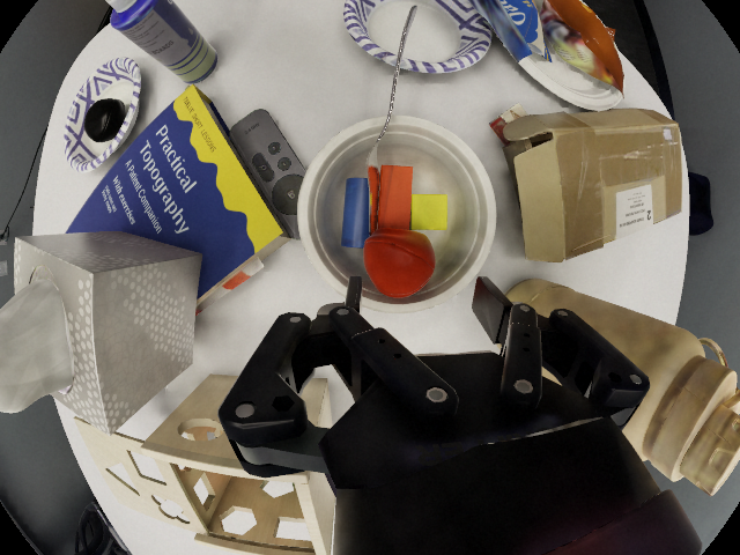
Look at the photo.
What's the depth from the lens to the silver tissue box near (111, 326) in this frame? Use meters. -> About 0.126m
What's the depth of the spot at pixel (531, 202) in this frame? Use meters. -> About 0.223m
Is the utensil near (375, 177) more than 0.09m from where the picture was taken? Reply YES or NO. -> YES
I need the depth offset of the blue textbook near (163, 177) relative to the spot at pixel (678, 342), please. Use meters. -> About 0.124m
